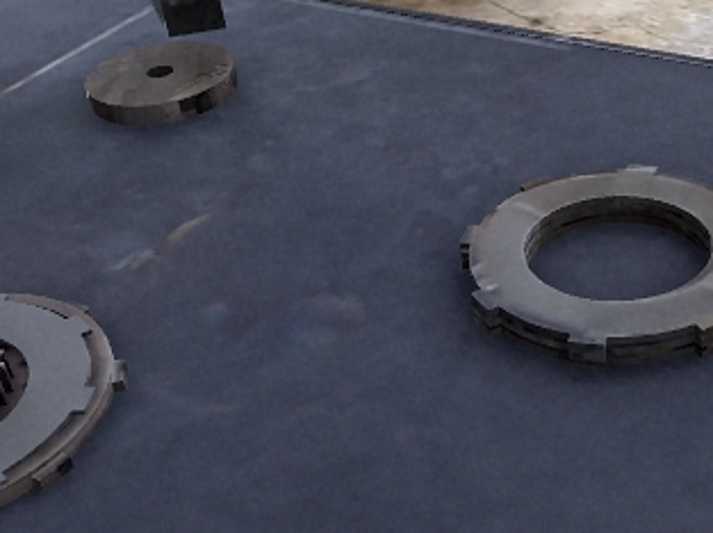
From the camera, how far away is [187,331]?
0.414 metres

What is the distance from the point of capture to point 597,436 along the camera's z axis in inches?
13.49

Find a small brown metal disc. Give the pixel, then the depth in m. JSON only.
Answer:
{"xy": [151, 92], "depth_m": 0.545}

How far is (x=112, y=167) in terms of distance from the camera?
20.27 inches

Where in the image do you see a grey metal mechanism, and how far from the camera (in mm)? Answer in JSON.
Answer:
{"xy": [197, 7], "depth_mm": 543}

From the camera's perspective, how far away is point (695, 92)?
1.652ft

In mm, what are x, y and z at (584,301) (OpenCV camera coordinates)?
(71, 11, 377)

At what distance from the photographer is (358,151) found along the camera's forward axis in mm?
499

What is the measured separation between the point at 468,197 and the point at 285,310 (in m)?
0.088

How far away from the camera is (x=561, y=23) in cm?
99.6

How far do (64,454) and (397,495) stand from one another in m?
0.098

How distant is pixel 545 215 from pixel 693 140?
0.089 meters

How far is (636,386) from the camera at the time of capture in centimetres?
35.8

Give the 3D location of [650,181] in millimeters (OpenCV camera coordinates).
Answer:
(104, -30, 429)

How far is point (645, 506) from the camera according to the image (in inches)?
12.49
